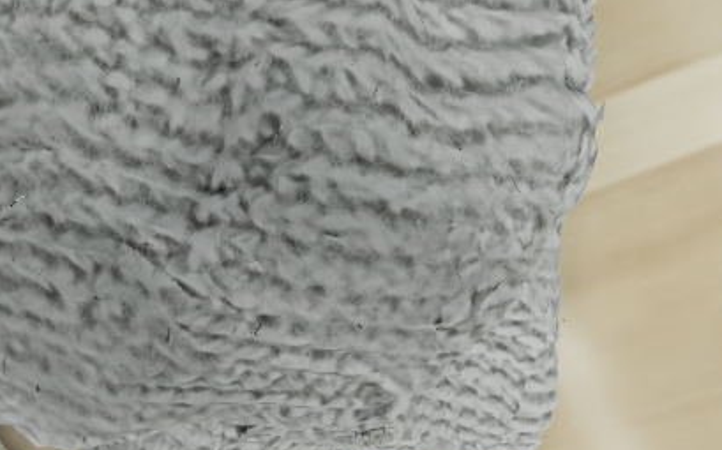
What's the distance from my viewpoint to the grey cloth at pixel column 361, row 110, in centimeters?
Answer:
6.6
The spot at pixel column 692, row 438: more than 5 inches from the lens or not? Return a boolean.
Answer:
True
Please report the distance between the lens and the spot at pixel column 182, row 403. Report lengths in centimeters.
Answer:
8.1
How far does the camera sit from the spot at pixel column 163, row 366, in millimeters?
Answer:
75
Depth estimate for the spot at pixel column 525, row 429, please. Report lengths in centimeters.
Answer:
14.3
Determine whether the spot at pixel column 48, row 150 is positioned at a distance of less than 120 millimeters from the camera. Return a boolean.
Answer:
True
